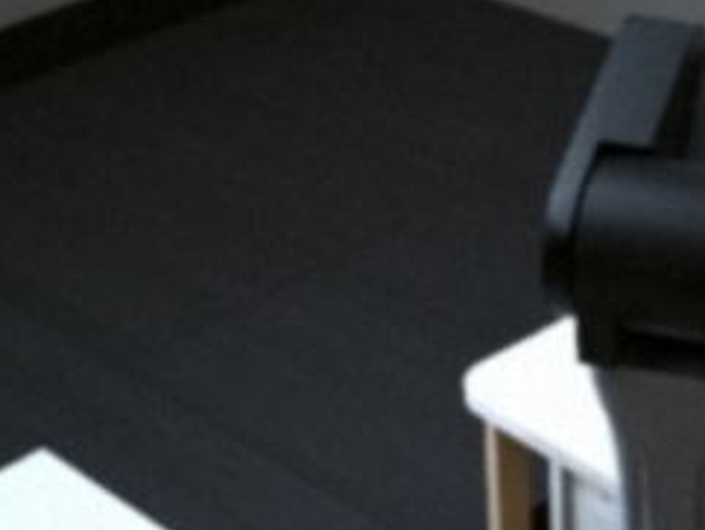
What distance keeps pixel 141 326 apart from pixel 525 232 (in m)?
0.533

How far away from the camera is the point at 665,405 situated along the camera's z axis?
700mm

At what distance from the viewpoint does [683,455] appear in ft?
2.329

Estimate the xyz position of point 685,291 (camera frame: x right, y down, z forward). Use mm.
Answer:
(115, 9, 664)

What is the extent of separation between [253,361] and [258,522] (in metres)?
0.323

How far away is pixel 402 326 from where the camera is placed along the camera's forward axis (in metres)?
2.440

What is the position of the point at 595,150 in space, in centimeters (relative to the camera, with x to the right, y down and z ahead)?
(8.7, -4.1, 69.0)

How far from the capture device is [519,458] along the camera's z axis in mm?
1348

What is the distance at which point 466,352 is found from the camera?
2376 millimetres

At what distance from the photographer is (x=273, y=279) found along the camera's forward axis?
8.418ft

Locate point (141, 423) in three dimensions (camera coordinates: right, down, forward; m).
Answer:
(-0.244, 0.183, 2.298)

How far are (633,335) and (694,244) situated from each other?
2.44 inches

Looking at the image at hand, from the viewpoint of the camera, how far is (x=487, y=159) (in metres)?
2.825

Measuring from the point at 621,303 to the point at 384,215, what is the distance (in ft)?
6.634

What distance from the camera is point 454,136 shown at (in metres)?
2.900

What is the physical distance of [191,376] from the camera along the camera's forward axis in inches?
93.60
